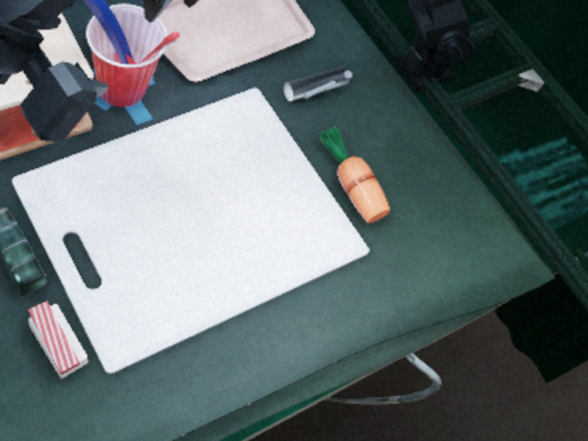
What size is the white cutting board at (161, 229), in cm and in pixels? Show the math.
Physical span ≈ 36.3 cm
Edges: (59, 277), (308, 161)
Span in pixels = √((308 - 59)² + (277 - 161)²) = 275 px
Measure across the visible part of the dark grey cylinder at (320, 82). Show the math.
Physical span ≈ 10.0 cm
Edges: (284, 93), (352, 74)
Span in pixels = √((352 - 284)² + (93 - 74)²) = 71 px
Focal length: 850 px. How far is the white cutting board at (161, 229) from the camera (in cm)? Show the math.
Distance = focal length × physical span / span in pixels = 850 × 36.3 / 275 = 112.2 cm
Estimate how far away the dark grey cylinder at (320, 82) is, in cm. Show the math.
Distance = focal length × physical span / span in pixels = 850 × 10.0 / 71 = 119.7 cm
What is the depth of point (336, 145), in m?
1.12
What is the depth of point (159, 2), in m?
0.89
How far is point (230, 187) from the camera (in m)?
1.09
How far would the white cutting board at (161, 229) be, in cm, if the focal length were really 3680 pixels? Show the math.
Distance = focal length × physical span / span in pixels = 3680 × 36.3 / 275 = 485.8 cm
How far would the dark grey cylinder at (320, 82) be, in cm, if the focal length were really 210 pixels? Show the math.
Distance = focal length × physical span / span in pixels = 210 × 10.0 / 71 = 29.6 cm
